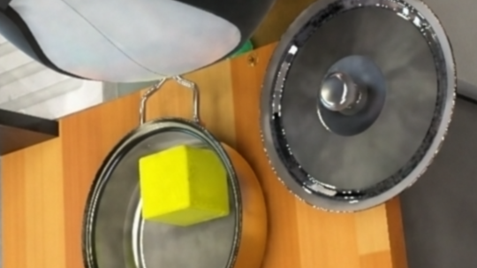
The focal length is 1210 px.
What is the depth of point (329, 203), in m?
0.52
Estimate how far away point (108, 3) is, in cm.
35.2
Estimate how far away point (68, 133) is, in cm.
65.2
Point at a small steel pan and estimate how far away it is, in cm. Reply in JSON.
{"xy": [137, 257], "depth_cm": 59.6}
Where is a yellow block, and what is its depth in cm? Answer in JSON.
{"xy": [186, 177], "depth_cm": 54.2}
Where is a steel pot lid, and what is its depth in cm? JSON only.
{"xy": [369, 80], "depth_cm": 51.5}
